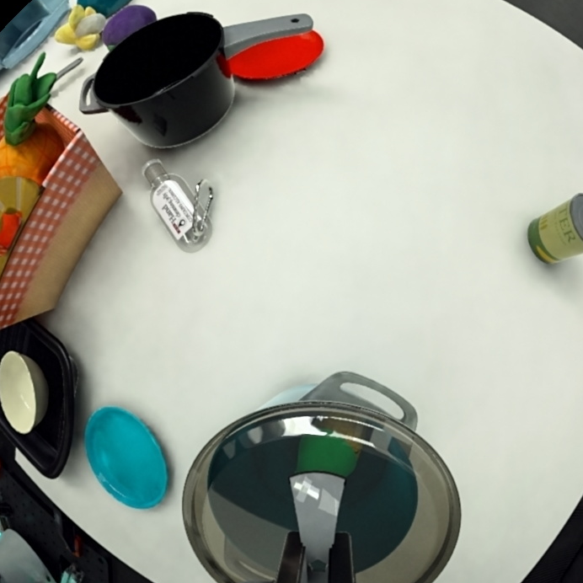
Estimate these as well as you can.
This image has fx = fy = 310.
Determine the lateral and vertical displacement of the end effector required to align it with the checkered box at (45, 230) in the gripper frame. Left 21.8 centimeters, up 16.2 centimeters
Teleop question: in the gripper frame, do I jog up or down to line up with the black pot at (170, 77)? Up
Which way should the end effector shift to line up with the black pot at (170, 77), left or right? Left
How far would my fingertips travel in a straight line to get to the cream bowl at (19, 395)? 35.8 centimeters
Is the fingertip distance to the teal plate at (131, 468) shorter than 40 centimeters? Yes
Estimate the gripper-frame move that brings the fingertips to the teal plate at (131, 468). Left 18.0 centimeters, down 3.8 centimeters, forward 12.8 centimeters
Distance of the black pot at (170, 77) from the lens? 21.2 centimeters
